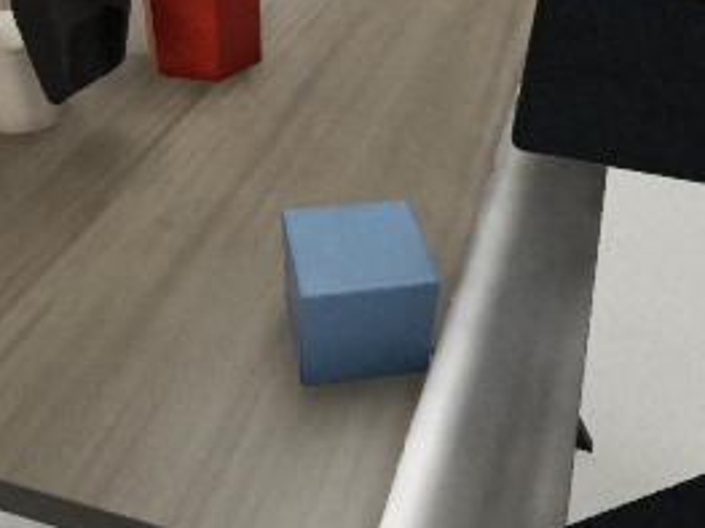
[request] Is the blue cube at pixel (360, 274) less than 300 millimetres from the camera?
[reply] yes
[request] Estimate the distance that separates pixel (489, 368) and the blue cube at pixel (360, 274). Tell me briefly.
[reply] 38 millimetres or so.
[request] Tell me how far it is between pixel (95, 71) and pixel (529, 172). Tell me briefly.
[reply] They're about 136 millimetres apart.
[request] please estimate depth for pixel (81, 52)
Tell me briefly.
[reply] 235 millimetres or so.
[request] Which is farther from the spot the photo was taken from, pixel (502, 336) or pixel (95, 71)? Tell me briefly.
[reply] Pixel (95, 71) lies farther out.
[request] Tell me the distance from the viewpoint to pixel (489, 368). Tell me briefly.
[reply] The camera is 182 millimetres from pixel (489, 368).
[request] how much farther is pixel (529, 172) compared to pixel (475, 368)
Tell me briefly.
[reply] Looks like 57 millimetres.
